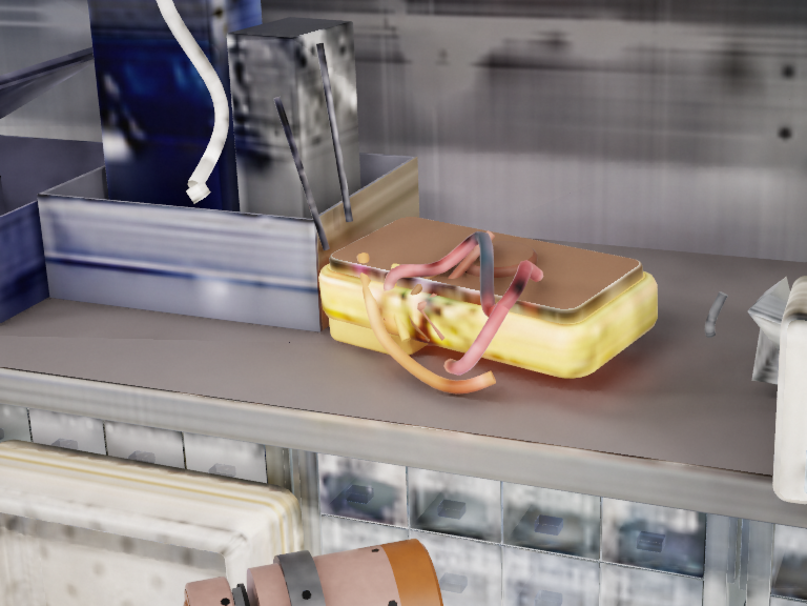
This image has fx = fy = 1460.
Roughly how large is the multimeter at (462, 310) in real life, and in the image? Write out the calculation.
Real span ≈ 17.9 cm
Edge pixels: (319, 283), (631, 343)
Span in pixels = sqrt((631 - 319)^2 + (343 - 283)^2) = 318 px
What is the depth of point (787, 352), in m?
0.586
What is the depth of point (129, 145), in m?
0.929
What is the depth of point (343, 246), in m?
0.861
